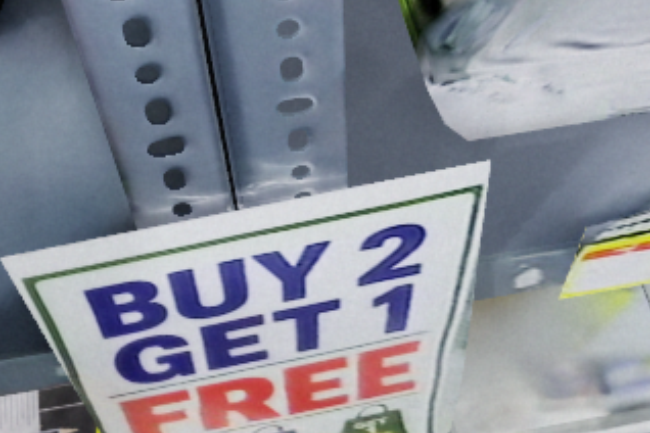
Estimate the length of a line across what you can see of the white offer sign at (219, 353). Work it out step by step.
Physical span ≈ 20.5 cm
Edge pixels: (71, 383), (471, 303)
Apparent span = sqrt((471 - 71)^2 + (383 - 303)^2) = 408 px
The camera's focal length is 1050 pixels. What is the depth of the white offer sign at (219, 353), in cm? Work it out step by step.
Distance = focal length * physical span / apparent span = 1050 * 20.5 / 408 = 52.8 cm
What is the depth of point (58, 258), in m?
0.438
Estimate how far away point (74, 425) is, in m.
0.881
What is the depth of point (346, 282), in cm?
49.8
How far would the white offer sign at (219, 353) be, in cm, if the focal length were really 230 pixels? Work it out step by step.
Distance = focal length * physical span / apparent span = 230 * 20.5 / 408 = 11.6 cm
